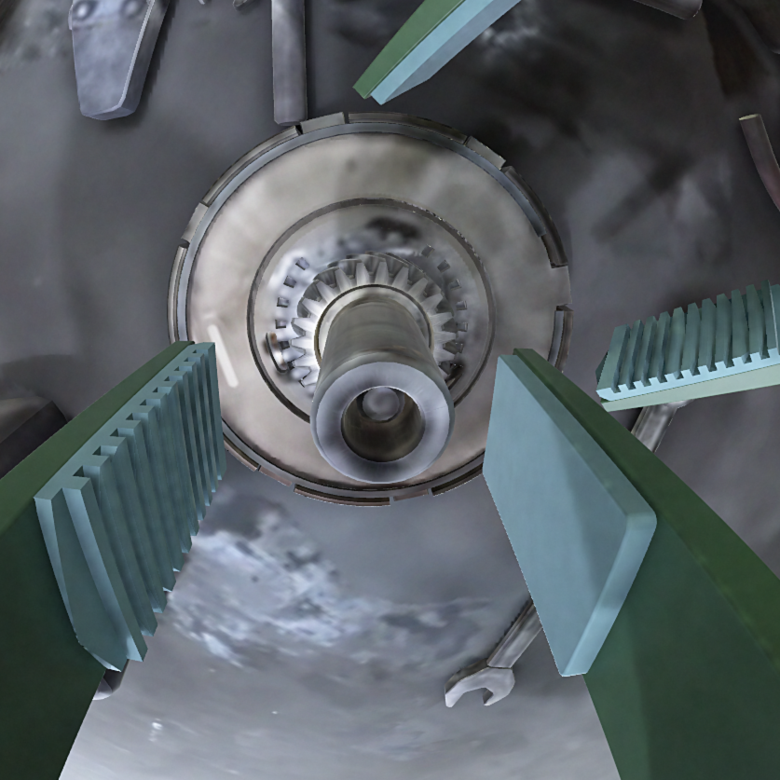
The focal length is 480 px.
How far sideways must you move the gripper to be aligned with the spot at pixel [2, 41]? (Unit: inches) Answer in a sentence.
To be in line with the spot at pixel [2, 41], the fingertips should slide 5.9 inches left.
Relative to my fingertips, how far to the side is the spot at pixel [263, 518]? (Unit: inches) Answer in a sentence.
I need to move sideways to line up with the spot at pixel [263, 518], and the move is 1.7 inches left.
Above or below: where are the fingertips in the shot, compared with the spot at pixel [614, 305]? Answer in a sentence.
The fingertips appear below the spot at pixel [614, 305] in the shot.
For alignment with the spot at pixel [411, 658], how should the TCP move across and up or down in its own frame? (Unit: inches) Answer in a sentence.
You point straight at the spot at pixel [411, 658] after moving 1.2 inches right and 8.0 inches down.
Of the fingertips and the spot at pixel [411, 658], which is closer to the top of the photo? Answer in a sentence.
The fingertips are nearer the top of the photo than the spot at pixel [411, 658].
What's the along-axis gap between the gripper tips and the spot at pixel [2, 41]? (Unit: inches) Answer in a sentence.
Along the tool axis, the spot at pixel [2, 41] sits beyond the tool tip by 3.9 inches.
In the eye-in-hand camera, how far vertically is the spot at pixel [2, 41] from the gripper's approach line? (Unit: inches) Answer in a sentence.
Looking through the wrist camera, the vertical separation between the gripper's forward line and the spot at pixel [2, 41] is 4.8 inches up.
